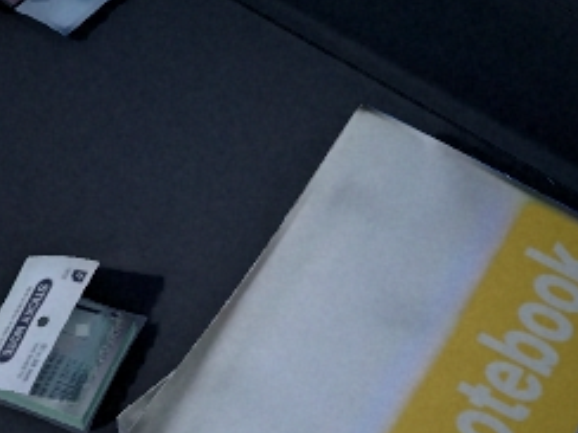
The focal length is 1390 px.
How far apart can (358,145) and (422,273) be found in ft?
0.22

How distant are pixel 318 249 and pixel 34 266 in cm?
12.1

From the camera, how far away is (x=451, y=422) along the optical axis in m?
0.53

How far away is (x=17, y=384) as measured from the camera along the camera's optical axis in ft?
1.78

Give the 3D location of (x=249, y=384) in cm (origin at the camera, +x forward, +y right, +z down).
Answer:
(53.6, -1.5, 6.5)

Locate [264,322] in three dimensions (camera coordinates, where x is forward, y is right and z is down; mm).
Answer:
(552, -10, 42)

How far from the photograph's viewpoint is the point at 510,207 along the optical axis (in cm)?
59.0

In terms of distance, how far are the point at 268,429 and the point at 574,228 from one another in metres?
0.16

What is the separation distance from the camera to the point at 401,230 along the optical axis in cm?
57.9

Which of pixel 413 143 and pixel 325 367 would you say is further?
pixel 413 143

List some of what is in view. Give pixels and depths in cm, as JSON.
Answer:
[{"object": "small green-white note pack", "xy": [72, 339], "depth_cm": 57.4}]

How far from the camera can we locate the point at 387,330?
0.55 metres

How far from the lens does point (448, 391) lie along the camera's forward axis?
538 millimetres

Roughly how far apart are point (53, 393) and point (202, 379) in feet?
0.22

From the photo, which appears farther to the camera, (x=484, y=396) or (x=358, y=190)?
(x=358, y=190)

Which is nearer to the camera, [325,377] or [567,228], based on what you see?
[325,377]

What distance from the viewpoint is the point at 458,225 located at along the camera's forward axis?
583 mm

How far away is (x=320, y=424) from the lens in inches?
20.75
